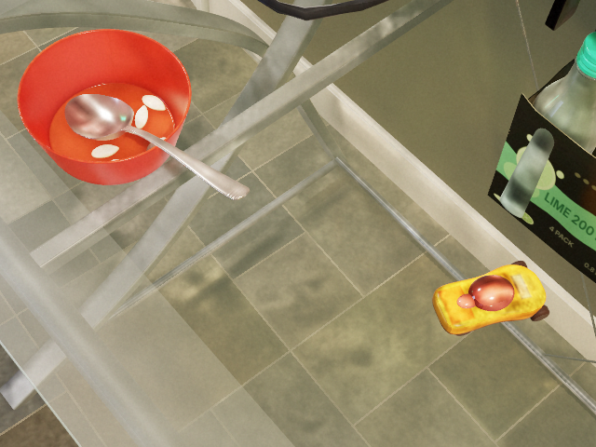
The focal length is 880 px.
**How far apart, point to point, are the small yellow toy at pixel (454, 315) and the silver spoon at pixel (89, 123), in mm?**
Around 303 millimeters, point to point.

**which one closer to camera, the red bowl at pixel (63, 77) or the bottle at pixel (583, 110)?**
That would be the bottle.

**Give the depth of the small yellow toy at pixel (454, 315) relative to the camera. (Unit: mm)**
About 583 millimeters.

